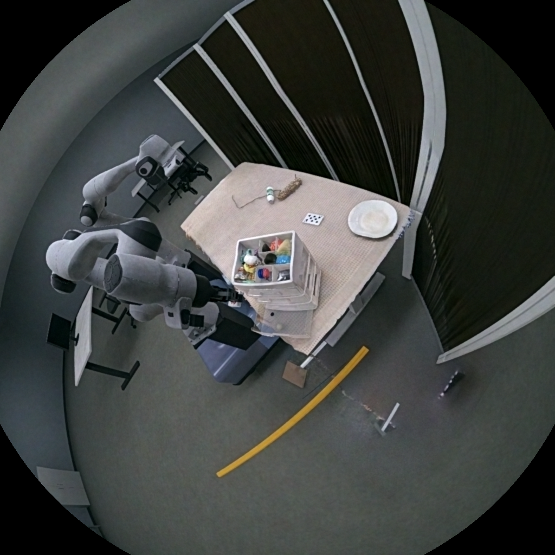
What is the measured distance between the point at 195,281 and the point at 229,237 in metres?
0.774

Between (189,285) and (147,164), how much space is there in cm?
60.4

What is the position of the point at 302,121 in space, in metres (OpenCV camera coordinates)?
(0.159, -0.986, 1.115)

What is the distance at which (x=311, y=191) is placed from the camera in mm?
1017

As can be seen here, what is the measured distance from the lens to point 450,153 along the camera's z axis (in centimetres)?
45.1

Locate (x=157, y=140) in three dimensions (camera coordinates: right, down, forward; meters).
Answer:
(-0.449, -0.514, 0.607)

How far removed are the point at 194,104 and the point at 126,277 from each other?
5.524 feet

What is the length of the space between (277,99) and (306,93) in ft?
0.727

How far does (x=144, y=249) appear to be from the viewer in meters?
0.388

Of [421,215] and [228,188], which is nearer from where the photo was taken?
[421,215]

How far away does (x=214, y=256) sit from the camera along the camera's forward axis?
1139 millimetres

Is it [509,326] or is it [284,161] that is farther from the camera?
[284,161]

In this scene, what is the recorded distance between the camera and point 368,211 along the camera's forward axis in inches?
31.70

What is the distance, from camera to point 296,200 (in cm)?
103.8

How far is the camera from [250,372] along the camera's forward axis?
134.8 centimetres

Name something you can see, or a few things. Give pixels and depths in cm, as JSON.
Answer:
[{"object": "white plate", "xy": [383, 224], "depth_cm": 74.7}, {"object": "brown square panel", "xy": [297, 379], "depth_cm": 131.9}]

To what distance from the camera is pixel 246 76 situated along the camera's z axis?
3.033ft

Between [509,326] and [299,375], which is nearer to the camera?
[509,326]
